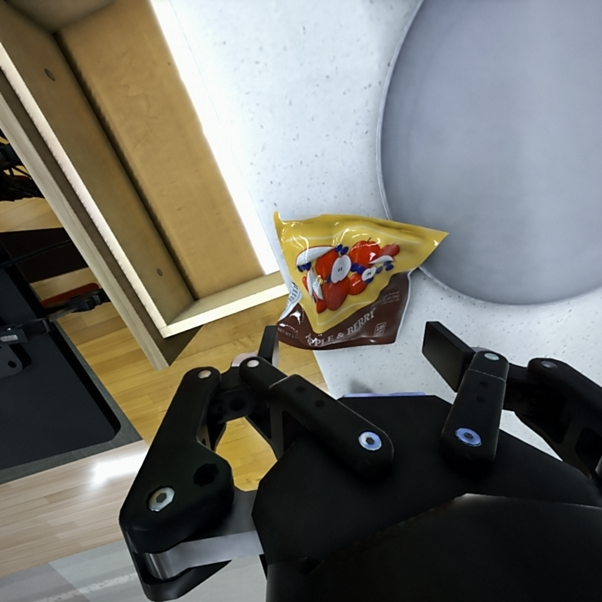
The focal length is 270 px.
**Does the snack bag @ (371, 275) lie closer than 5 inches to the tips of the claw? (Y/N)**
Y

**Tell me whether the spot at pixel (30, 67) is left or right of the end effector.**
left

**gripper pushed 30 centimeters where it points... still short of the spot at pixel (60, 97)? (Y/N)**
N

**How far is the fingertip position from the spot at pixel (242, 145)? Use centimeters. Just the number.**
15.8

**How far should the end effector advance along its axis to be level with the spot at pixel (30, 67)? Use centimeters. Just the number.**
16.9

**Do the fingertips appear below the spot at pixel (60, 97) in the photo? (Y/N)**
Y

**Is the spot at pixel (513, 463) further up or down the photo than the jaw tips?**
down

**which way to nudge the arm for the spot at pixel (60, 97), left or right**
left

